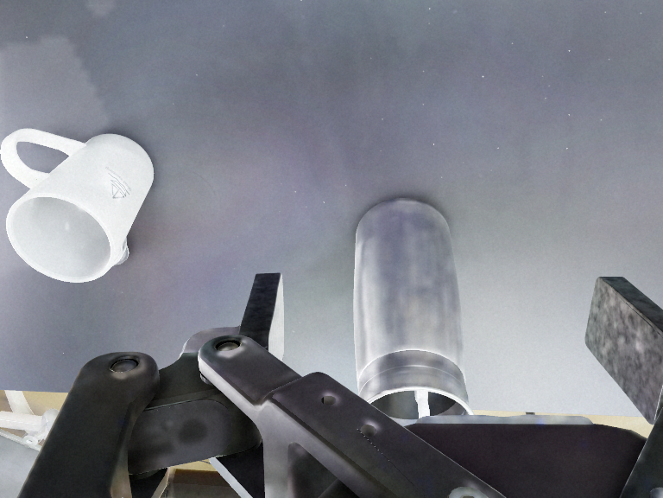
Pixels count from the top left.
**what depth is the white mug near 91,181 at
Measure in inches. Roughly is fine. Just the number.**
18

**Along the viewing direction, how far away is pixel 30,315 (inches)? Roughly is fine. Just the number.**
27

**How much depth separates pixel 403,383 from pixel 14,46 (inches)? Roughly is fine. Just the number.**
4

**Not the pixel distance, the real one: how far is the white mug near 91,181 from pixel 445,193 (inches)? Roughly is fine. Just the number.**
12

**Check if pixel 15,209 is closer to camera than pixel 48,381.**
yep

